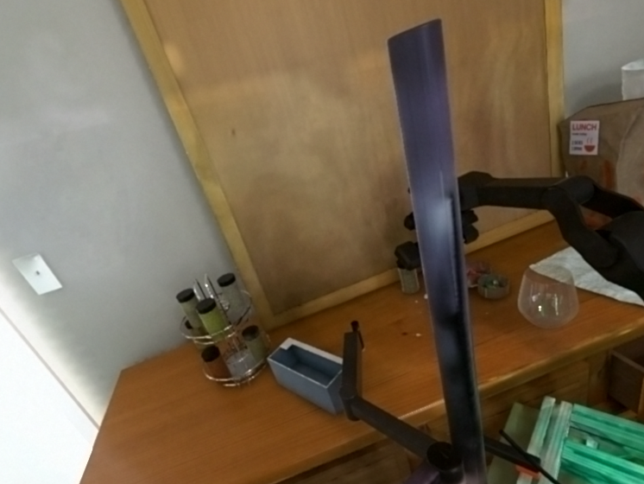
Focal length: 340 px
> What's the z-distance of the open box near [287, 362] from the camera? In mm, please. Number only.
749
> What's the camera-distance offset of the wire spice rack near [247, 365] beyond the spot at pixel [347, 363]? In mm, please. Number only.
262
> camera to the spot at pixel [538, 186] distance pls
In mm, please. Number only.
541
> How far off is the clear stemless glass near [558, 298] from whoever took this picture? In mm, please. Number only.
665
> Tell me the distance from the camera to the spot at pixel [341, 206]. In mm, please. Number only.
885
